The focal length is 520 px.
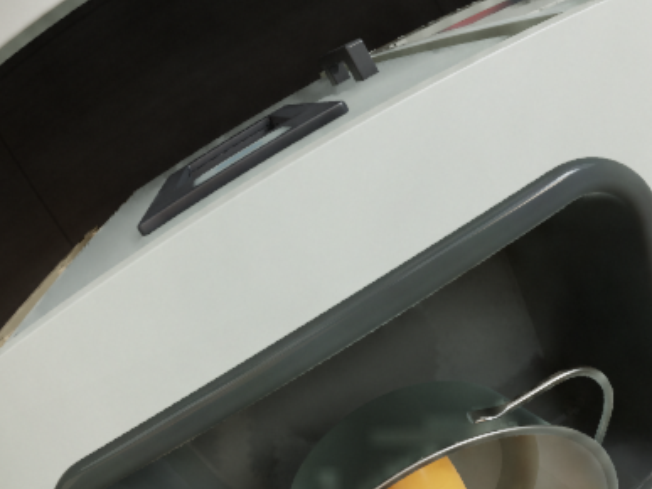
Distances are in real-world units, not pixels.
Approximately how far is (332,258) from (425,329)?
0.097m

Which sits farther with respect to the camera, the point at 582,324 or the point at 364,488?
the point at 582,324

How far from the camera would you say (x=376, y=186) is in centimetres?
13.8

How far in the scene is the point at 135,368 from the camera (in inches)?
5.40

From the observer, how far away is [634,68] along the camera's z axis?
0.146m

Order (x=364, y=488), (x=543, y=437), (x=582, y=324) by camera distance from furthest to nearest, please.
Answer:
(x=582, y=324), (x=543, y=437), (x=364, y=488)

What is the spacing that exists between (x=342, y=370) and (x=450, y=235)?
97 mm

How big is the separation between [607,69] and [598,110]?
0.045 ft

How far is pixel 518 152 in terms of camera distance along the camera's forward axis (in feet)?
0.474

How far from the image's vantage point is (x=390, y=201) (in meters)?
0.140

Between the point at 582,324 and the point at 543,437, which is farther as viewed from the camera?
the point at 582,324

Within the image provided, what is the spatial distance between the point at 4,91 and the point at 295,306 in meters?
0.640

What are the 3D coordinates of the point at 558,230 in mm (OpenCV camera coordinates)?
(96, -7, 201)

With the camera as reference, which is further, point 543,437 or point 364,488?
point 543,437

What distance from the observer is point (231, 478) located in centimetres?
22.2

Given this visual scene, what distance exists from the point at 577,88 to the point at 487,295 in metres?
0.108

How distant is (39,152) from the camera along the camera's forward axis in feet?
2.000

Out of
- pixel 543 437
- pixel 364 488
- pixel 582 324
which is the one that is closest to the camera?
pixel 364 488

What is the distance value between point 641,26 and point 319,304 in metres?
0.140

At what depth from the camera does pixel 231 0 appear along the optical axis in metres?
0.615

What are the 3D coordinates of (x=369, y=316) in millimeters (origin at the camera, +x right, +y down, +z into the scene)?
(12, 20, 142)

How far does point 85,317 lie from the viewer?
130mm

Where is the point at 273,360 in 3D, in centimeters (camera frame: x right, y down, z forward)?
(-1.4, 3.2, 14.0)
